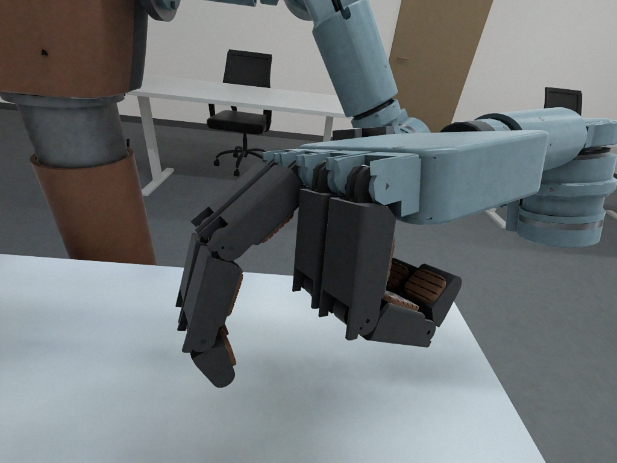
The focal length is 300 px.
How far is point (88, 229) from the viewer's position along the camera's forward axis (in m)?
0.551

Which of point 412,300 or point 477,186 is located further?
point 412,300

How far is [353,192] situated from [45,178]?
60.2 centimetres

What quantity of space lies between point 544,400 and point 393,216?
1.534m

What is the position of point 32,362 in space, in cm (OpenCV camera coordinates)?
(-31.2, 14.9, 33.9)

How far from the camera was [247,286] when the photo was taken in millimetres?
478

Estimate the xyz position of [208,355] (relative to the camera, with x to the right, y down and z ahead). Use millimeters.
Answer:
(-48, 59, 144)

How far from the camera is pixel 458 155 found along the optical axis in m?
0.109

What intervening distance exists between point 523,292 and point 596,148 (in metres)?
1.830

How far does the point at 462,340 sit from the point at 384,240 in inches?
15.86

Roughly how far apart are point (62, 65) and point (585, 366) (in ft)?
6.506

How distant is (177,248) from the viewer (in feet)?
5.691

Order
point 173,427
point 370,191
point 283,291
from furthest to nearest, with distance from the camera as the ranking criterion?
point 283,291 > point 173,427 > point 370,191

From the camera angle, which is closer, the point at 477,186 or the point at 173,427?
the point at 477,186

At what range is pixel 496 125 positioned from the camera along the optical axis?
186 mm

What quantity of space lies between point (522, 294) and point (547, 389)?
62.0 centimetres

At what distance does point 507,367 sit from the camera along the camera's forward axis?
4.195ft

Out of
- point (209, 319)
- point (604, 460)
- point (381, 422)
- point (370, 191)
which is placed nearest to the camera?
point (370, 191)

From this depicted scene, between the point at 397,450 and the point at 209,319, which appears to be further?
the point at 397,450

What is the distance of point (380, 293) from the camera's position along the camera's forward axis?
0.116 metres

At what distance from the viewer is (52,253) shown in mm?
1591

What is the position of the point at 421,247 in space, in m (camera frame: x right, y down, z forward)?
(0.761, 0.108, 2.014)

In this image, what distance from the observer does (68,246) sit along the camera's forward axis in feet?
1.898
